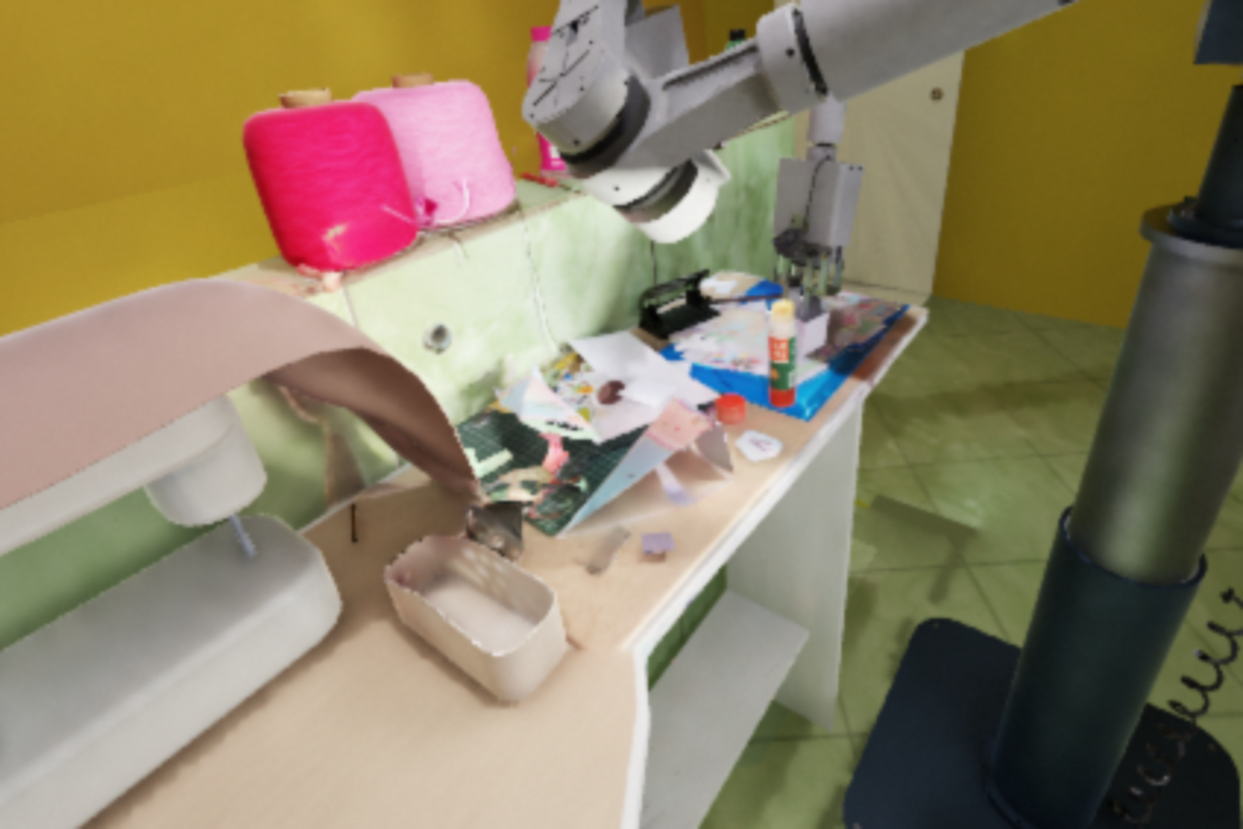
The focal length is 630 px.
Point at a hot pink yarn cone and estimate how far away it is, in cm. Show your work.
Pixel: (356, 209)
Endpoints: (301, 91), (359, 266)
Span in the image = sqrt((359 - 301)^2 + (266 - 91)^2) = 184 px
Real span: about 16.1 cm
Depth = focal length * real span / span in the image = 630 * 16.1 / 184 = 55.1 cm
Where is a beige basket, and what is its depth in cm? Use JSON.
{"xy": [493, 642], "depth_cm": 47.3}
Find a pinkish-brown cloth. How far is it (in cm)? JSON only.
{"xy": [42, 408], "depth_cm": 29.8}
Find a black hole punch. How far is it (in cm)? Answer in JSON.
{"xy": [666, 320], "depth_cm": 92.1}
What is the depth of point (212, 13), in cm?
170.7
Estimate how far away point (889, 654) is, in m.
1.57
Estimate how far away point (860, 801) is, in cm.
107.0
